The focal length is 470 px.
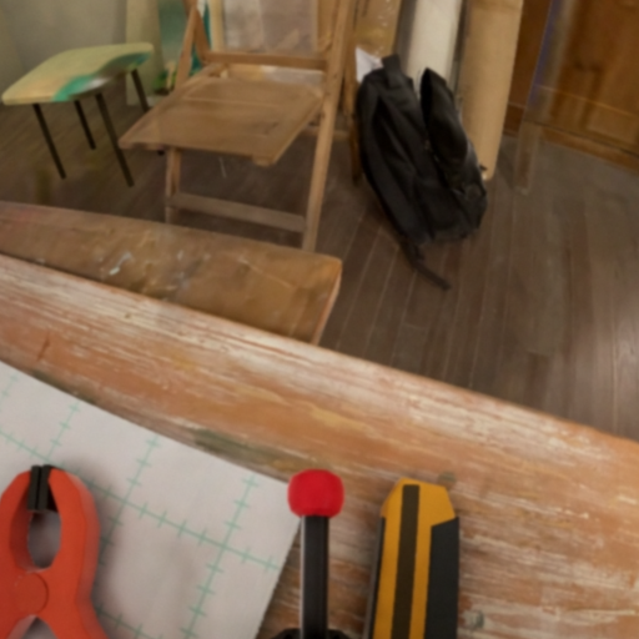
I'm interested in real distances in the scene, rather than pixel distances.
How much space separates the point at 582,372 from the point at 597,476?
99.3 cm

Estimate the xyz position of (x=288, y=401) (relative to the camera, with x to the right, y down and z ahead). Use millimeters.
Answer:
(-14, 38, 216)

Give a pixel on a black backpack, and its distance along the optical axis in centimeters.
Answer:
(432, 164), 113.9 centimeters

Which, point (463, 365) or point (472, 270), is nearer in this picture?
point (463, 365)

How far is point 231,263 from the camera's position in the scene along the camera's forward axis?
0.920 feet

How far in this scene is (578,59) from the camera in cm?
139.2

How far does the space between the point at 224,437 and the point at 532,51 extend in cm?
175.1

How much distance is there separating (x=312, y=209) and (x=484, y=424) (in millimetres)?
977

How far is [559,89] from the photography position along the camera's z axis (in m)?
1.509

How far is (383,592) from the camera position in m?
0.153

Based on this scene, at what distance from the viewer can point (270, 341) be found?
235 mm

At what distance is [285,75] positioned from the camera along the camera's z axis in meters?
1.105

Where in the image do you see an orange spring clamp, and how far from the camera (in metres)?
(45,589), 0.142 metres

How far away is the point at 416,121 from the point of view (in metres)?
1.069

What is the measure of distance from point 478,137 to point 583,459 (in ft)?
4.428

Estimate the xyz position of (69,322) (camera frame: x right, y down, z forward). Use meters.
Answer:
(-0.146, -0.001, 0.248)

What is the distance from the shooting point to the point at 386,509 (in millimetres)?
174

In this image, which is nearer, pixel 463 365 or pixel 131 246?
pixel 131 246

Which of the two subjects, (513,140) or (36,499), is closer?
(36,499)
